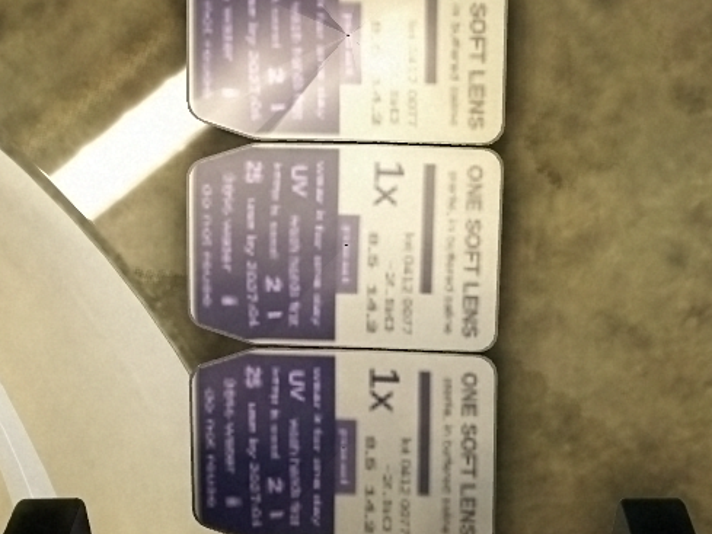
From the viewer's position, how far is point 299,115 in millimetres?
135

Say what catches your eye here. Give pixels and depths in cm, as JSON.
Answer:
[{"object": "blister strip", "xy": [265, 419], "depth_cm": 13.9}]

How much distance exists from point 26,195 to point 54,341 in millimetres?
44

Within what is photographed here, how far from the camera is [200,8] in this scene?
13.4 cm

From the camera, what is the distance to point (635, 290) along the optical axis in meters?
0.14

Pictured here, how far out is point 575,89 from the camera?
14.3cm

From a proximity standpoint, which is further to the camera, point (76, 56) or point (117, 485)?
point (117, 485)

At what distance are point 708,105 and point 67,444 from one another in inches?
7.62

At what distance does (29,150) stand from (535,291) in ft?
0.26

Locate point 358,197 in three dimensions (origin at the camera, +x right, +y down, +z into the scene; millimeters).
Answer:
(0, -10, 136)

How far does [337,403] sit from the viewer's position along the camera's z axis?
139 millimetres

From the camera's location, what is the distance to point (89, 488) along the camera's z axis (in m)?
0.26

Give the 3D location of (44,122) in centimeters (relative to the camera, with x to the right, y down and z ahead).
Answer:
(-4.6, -2.1, 14.3)

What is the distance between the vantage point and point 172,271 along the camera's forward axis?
0.14 m

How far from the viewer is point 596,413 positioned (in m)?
0.15

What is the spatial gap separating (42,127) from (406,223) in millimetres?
56

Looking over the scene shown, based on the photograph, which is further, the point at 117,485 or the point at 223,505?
the point at 117,485

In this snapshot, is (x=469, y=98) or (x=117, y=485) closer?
(x=469, y=98)
